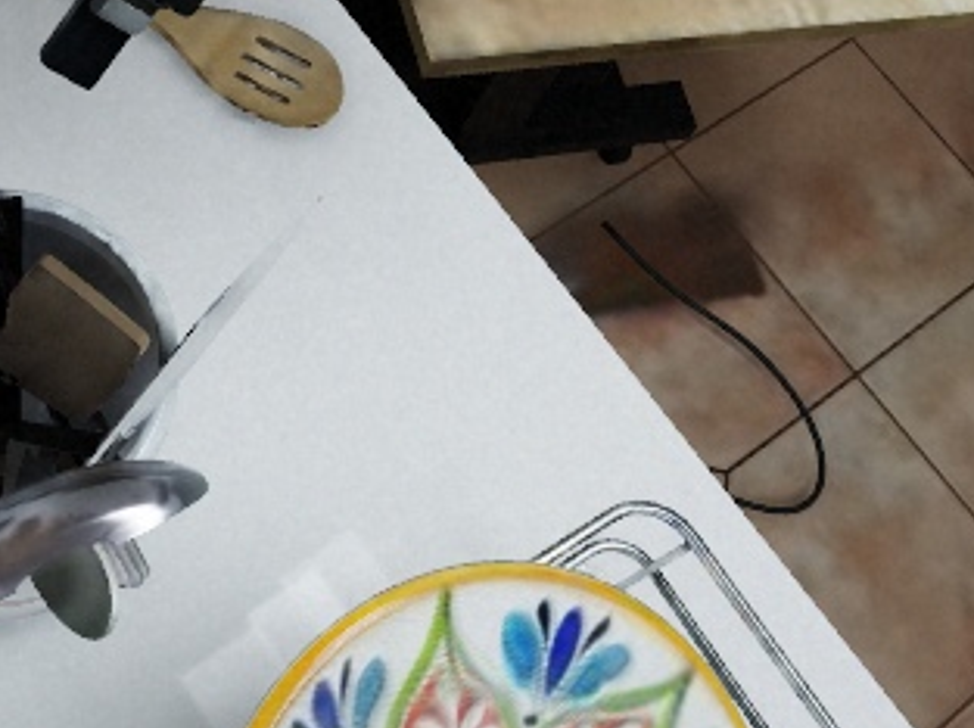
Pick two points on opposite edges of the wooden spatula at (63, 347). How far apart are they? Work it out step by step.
Real span ≈ 4.9 cm
Edges: (9, 302), (117, 391)
Apparent span = √((117 − 9)² + (391 − 302)²) = 140 px
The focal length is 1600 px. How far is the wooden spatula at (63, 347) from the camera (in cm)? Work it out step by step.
Distance from the camera = focal length × real span ÷ apparent span = 1600 × 4.9 ÷ 140 = 56.0 cm
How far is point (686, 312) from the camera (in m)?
2.009
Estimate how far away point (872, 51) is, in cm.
225.7
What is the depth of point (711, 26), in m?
1.247
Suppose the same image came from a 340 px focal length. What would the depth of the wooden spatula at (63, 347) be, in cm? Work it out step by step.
Distance from the camera = focal length × real span ÷ apparent span = 340 × 4.9 ÷ 140 = 11.9 cm
